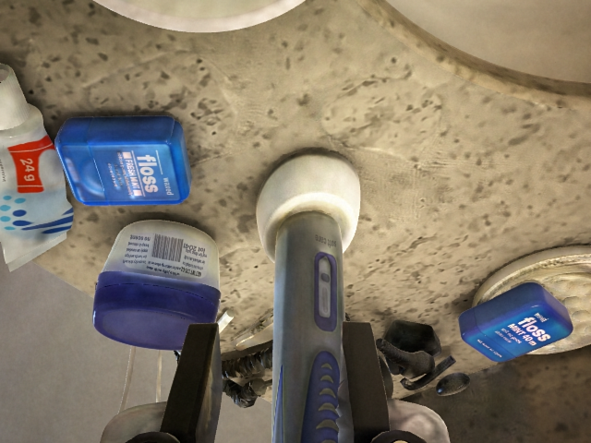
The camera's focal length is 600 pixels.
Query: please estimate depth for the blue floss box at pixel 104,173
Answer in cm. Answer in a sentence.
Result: The image puts the blue floss box at pixel 104,173 at a depth of 25.7 cm.
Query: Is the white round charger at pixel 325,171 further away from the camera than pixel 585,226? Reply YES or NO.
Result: NO.
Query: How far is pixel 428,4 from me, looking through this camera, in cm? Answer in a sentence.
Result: In this image, the depth of pixel 428,4 is roughly 27.7 cm.
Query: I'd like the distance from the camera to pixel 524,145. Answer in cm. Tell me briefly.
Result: Pixel 524,145 sits 26.8 cm from the camera.
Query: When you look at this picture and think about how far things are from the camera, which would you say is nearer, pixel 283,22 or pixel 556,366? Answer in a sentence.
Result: In this photo, of pixel 283,22 and pixel 556,366, the one closer to the camera is pixel 283,22.
